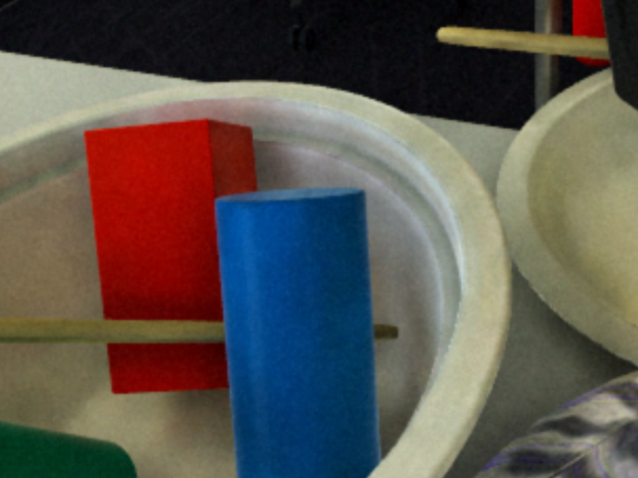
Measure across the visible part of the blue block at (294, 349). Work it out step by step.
Real size ≈ 2.8 cm
Edges: (227, 355), (374, 344)
Size in pixels = √((374 - 227)² + (355 - 344)²) = 147 px
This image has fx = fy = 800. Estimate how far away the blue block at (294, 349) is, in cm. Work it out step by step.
Distance = focal length · real size / size in pixels = 800 · 2.8 / 147 = 15.2 cm
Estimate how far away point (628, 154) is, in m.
0.253
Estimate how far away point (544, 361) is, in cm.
20.0
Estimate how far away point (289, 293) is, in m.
0.146
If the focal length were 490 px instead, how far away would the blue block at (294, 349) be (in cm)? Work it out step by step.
Distance = focal length · real size / size in pixels = 490 · 2.8 / 147 = 9.3 cm
